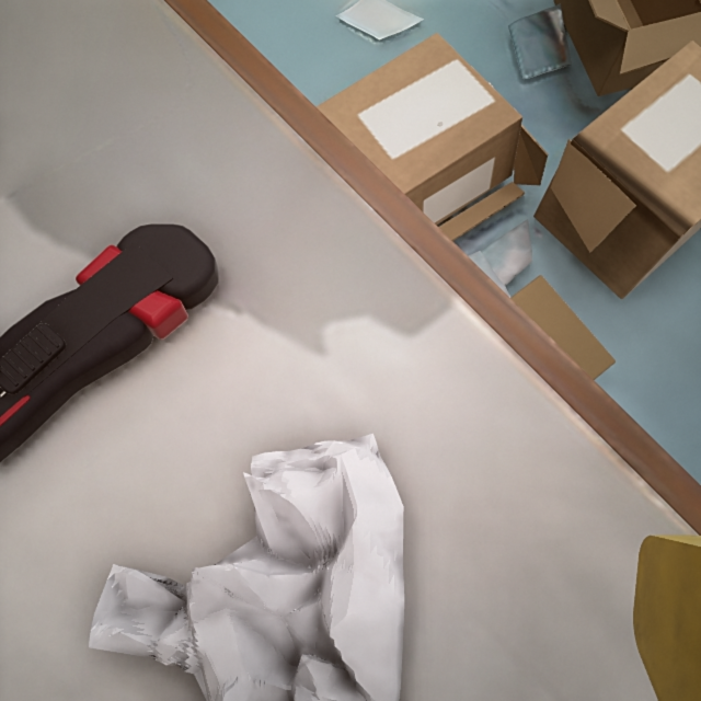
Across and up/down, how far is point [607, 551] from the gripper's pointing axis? Right 0.104 meters, down 0.088 meters
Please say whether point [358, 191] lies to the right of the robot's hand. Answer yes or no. Yes
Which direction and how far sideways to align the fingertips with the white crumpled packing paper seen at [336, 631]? Right 0.004 meters
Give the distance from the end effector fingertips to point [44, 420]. Roughly 0.219 meters
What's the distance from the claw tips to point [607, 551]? Roughly 0.219 meters
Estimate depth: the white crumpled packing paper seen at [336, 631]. Roughly 0.236 meters
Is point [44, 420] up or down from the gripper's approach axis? Down
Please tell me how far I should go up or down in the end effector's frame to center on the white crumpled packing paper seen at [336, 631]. Down 0.090 meters
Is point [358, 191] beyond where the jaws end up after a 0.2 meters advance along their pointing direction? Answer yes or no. Yes
